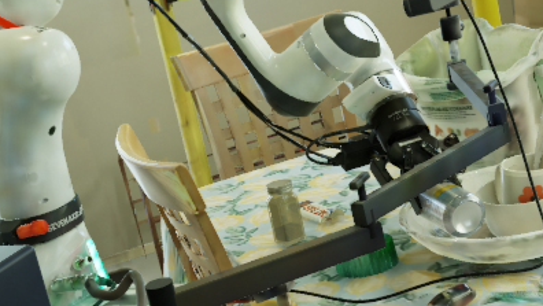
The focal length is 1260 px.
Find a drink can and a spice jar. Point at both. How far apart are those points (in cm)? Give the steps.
Drink can: at (460, 222), depth ≈ 178.1 cm
Spice jar: at (279, 205), depth ≈ 205.7 cm
Offset in the image plane ≈ 23.9 cm
Depth offset = 205.7 − 178.1 = 27.6 cm
Total distance = √(offset in the image plane² + depth offset²) = √(23.9² + 27.6²) = 36.5 cm
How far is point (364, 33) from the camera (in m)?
1.885
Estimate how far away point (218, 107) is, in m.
2.940
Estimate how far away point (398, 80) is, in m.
1.902
